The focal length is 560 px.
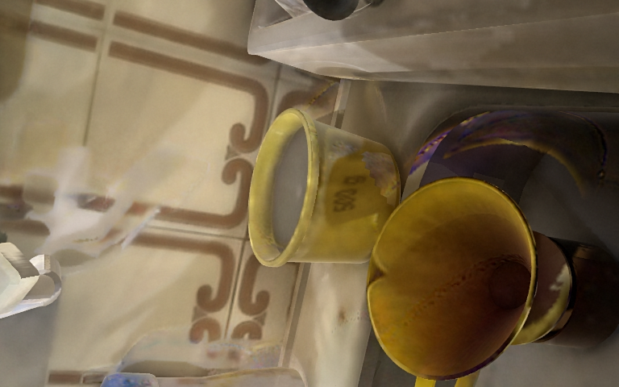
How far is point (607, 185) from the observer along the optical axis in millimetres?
413

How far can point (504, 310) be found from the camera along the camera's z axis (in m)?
0.381

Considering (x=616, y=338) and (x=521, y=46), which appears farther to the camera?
(x=616, y=338)

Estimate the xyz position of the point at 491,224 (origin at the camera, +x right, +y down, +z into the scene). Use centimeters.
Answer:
(11.7, 2.0, 36.2)

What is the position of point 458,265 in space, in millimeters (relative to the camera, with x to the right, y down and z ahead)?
(103, 50, 392)

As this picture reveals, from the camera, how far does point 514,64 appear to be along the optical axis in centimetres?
25.6

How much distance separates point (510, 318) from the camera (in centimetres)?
35.6

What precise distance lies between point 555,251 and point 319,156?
6.53 inches

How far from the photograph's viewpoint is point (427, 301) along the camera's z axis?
38.3 cm

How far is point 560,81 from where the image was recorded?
26.8 centimetres

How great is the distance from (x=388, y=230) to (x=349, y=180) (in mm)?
43

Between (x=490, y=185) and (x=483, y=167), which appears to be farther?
(x=483, y=167)

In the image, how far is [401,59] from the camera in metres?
0.316

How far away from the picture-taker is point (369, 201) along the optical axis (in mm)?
391

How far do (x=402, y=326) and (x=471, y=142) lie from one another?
15.9cm

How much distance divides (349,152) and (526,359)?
0.226m

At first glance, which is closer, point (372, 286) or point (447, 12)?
point (447, 12)

